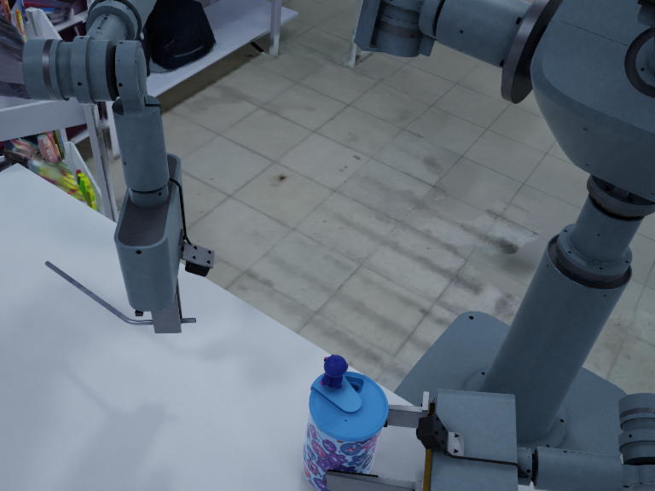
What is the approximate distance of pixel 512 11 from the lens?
3.028 ft

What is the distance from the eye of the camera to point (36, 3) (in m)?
2.26

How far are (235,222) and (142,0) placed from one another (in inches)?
73.64

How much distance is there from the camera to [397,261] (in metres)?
2.51

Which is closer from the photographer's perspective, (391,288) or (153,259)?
(153,259)

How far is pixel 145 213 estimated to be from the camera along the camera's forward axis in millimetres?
657

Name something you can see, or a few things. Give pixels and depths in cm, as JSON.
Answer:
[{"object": "light blue lid", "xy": [355, 402], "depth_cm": 67.8}, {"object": "silver metal straw", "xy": [114, 309], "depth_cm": 79.9}]

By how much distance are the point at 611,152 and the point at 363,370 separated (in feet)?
4.45

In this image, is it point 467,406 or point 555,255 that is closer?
point 467,406

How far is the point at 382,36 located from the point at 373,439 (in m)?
0.62

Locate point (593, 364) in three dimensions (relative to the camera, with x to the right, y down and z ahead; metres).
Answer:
(0.865, 0.388, 2.249)

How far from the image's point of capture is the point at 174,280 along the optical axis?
26.90 inches

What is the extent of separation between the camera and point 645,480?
2.164 ft

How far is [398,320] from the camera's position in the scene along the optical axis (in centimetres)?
229.8

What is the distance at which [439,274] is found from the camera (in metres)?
2.48

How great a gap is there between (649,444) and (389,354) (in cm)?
152.6

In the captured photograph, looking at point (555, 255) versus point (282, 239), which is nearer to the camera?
point (555, 255)

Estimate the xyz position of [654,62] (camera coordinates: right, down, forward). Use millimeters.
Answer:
(366, -205, 773)
